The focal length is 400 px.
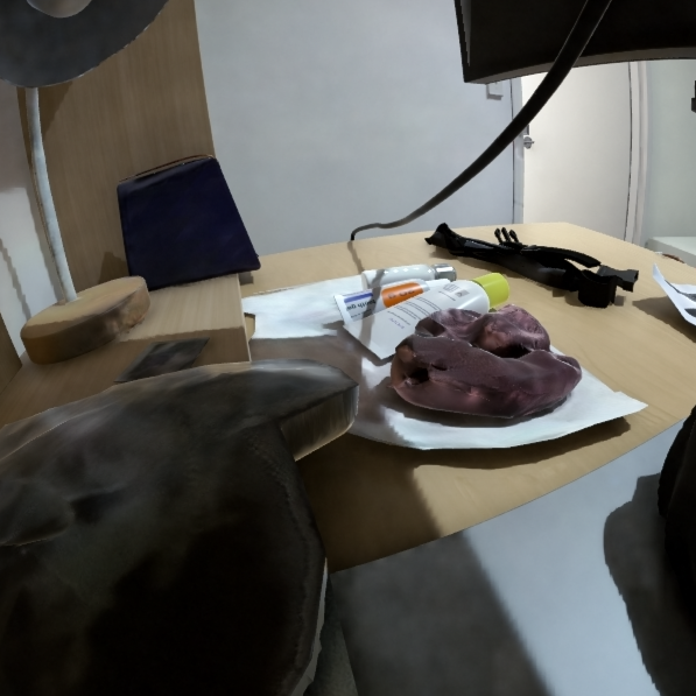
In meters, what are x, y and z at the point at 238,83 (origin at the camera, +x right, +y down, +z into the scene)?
(-0.322, -0.790, 0.985)

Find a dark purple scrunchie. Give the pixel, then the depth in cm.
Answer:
(500, 359), 17.4 cm

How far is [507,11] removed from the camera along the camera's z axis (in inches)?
4.56

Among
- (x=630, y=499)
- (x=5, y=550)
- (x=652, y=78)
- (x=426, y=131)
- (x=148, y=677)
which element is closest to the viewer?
(x=148, y=677)

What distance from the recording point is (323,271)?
1.368 ft

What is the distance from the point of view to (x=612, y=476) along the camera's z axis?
0.417 feet

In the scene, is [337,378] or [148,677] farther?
[337,378]

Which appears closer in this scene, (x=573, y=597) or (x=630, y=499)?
(x=573, y=597)

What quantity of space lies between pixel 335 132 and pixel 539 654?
1304 mm

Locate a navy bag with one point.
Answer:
[208,233]

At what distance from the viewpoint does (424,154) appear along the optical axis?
1.240m

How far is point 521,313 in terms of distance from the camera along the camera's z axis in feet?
0.678

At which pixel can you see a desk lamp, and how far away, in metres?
[48, 48], 0.156 metres

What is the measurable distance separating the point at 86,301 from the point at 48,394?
12.3cm

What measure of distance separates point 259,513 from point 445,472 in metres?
0.085

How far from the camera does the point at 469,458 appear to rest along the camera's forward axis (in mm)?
159

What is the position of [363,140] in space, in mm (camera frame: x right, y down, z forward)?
(47, -665, 1168)

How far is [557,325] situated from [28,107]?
473 millimetres

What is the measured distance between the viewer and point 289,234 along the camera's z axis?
1.240 meters

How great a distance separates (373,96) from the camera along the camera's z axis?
1.109 m
